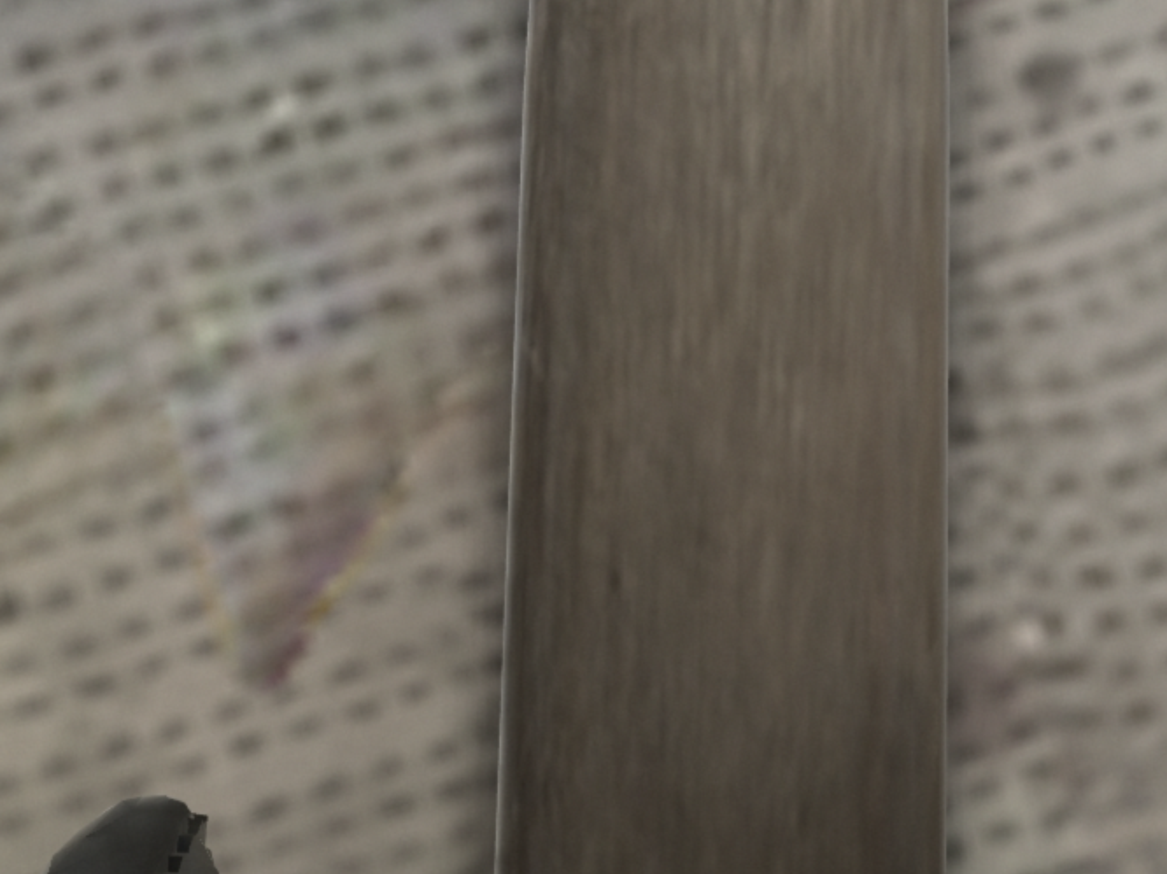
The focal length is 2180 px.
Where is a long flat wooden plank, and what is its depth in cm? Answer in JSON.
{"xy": [736, 91], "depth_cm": 15.9}
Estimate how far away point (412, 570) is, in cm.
17.7
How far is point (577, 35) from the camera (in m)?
0.16
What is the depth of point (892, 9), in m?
0.16
